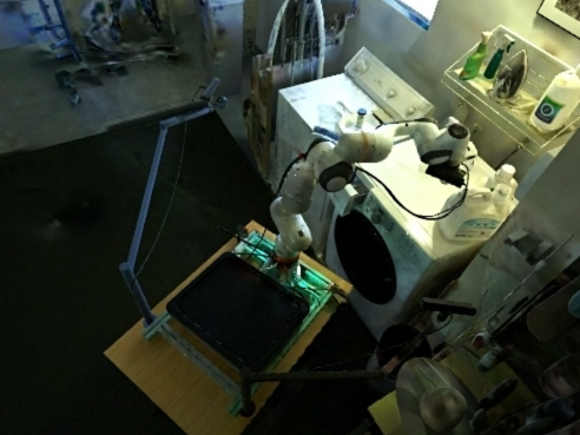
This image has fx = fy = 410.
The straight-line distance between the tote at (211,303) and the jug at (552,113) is 173 cm.
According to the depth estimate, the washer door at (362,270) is 222 cm from the camera.
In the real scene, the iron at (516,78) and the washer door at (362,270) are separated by 121 cm, point to point.
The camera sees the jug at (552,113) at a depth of 185 cm.
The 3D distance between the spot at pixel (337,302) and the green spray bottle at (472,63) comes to 138 cm.
